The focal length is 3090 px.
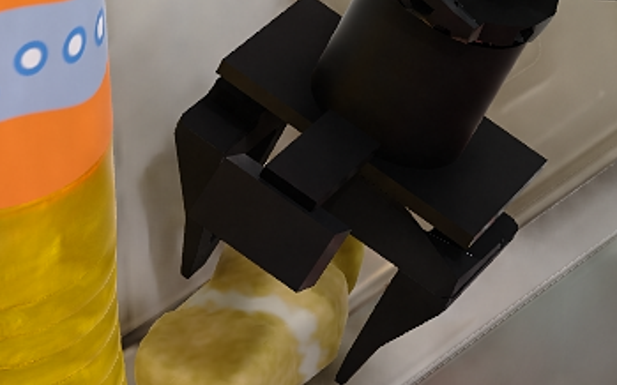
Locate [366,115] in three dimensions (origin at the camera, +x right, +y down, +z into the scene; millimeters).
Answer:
(19, -25, 1006)

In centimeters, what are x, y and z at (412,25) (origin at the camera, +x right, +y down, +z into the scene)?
(3.3, -5.3, 98.5)

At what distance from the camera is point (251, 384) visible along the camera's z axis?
1.046 m

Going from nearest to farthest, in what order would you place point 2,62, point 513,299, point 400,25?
1. point 2,62
2. point 400,25
3. point 513,299

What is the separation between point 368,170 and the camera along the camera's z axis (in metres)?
1.009

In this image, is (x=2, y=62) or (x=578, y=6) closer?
(x=2, y=62)

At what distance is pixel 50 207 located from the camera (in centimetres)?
91.4

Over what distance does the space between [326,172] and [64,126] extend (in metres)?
0.102

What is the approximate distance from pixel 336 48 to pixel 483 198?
0.070 m

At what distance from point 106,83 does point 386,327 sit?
0.168 m

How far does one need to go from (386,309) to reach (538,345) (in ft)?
0.450

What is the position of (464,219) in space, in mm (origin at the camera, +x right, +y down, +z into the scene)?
(51, 9, 1006)

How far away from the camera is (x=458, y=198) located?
1.014 m

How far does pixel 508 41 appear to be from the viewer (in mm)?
984

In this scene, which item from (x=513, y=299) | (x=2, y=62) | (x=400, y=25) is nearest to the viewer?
(x=2, y=62)

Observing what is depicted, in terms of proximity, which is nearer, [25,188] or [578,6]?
[25,188]

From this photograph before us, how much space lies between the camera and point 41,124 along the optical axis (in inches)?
35.22

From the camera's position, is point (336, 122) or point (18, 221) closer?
point (18, 221)

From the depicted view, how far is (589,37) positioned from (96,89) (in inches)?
12.84

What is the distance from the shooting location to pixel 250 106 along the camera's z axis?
3.422 ft

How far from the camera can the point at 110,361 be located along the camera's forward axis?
97.5cm

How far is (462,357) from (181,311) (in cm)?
11.1

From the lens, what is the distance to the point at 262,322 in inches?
41.85
